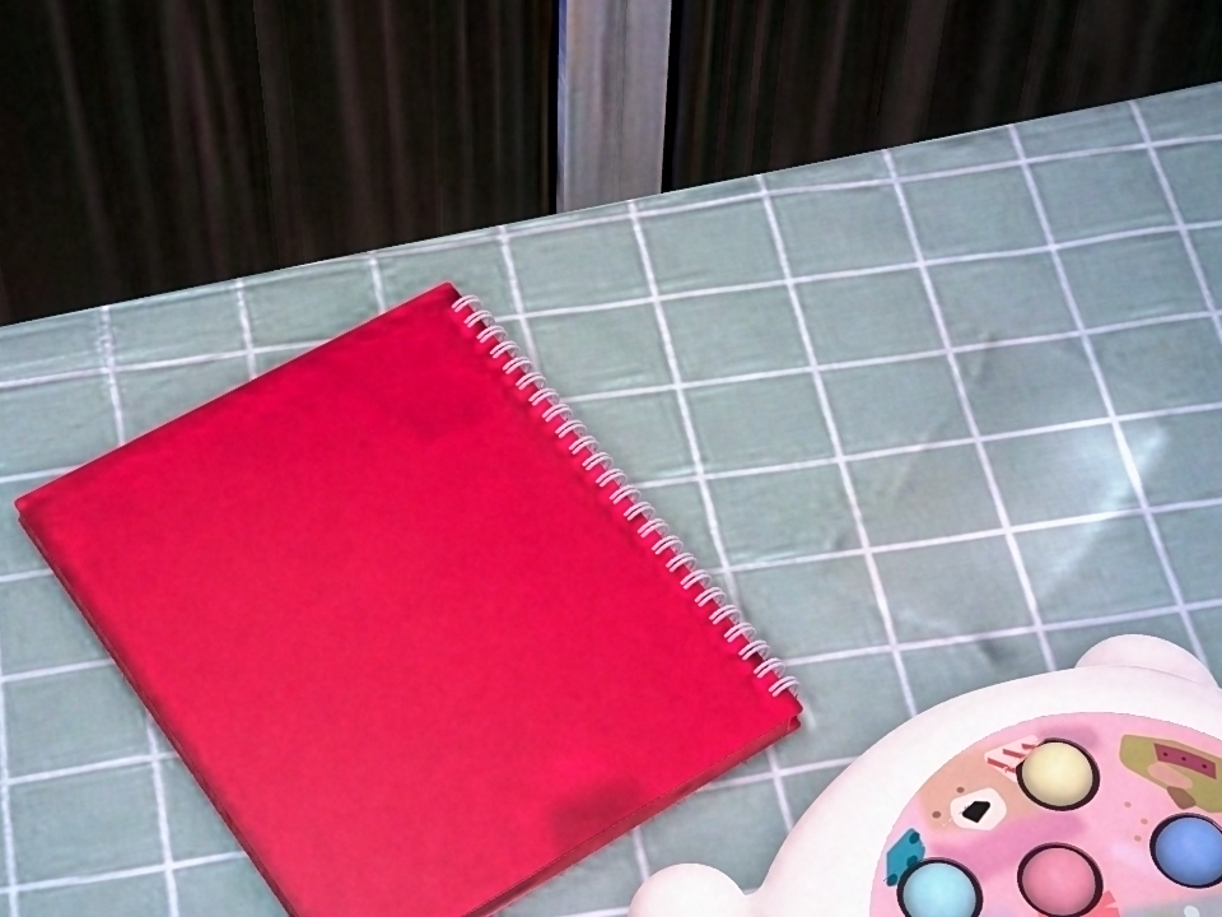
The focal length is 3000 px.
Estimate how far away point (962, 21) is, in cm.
152.5
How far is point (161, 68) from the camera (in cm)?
143.3
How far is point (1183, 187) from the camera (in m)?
1.080
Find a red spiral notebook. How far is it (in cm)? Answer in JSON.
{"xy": [279, 535], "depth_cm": 97.5}
